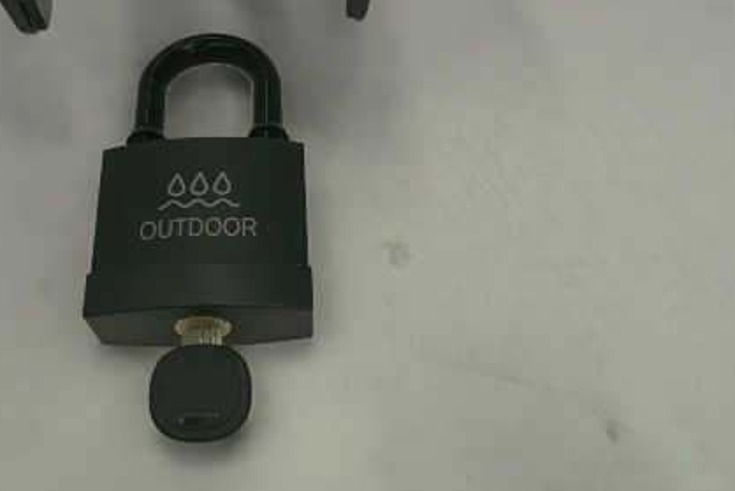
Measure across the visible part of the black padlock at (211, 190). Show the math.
Real size ~ 5.4 cm
Endpoints: (98, 190), (305, 190)
Size in the image = 305 - 98 = 207 px
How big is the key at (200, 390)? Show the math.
Real size ~ 2.9 cm
Endpoints: (200, 327), (200, 443)
Size in the image = 443 - 327 = 116 px
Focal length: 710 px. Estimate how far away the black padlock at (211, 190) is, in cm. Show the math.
Distance = focal length * real size / size in the image = 710 * 5.4 / 207 = 18.5 cm
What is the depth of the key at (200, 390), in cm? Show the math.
Distance = focal length * real size / size in the image = 710 * 2.9 / 116 = 17.8 cm
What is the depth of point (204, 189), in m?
0.180
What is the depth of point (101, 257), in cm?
17.7
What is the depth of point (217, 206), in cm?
17.8
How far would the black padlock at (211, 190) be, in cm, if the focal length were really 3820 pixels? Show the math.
Distance = focal length * real size / size in the image = 3820 * 5.4 / 207 = 99.7 cm
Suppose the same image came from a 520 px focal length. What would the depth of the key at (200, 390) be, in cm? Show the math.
Distance = focal length * real size / size in the image = 520 * 2.9 / 116 = 13.0 cm
